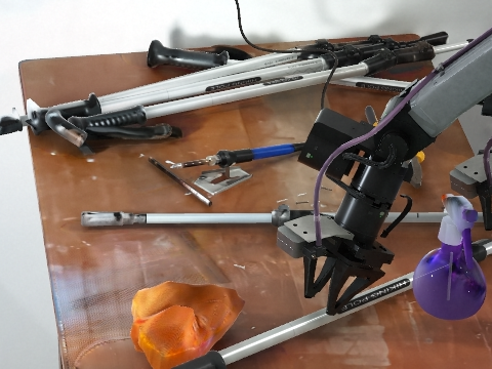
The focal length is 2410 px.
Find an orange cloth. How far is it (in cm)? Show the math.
Pixel: (188, 321)
Edge pixels: (132, 323), (230, 327)
Size in pixels = √((230 - 132)² + (327 - 323)²) = 98 px
Real size ≈ 12.0 cm
Distance from the camera = focal length · real size / size in pixels = 2410 · 12.0 / 98 = 295.1 cm
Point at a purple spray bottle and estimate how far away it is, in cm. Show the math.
Pixel: (435, 288)
Edge pixels: (428, 253), (469, 316)
Size in pixels = √((469 - 428)² + (316 - 253)²) = 75 px
Real size ≈ 9.3 cm
Distance from the camera = focal length · real size / size in pixels = 2410 · 9.3 / 75 = 298.8 cm
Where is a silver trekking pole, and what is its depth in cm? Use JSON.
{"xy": [382, 290], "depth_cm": 300.1}
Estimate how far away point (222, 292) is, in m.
2.92
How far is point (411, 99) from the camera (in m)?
2.82
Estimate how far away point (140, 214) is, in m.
3.14
